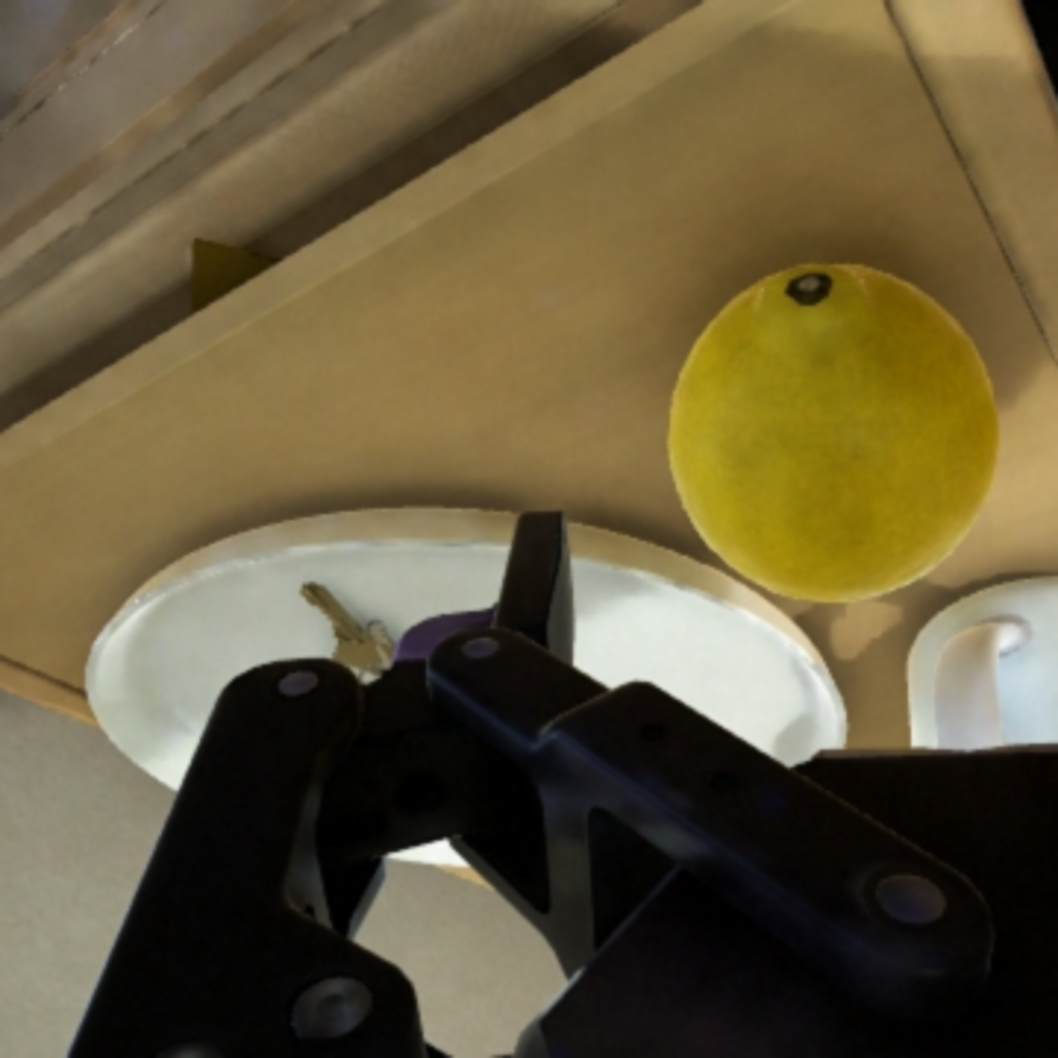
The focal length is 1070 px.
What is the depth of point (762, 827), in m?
0.084
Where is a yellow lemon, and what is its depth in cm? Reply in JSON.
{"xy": [812, 436], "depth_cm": 19.4}
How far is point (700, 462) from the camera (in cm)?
21.0
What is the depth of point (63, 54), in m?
0.454
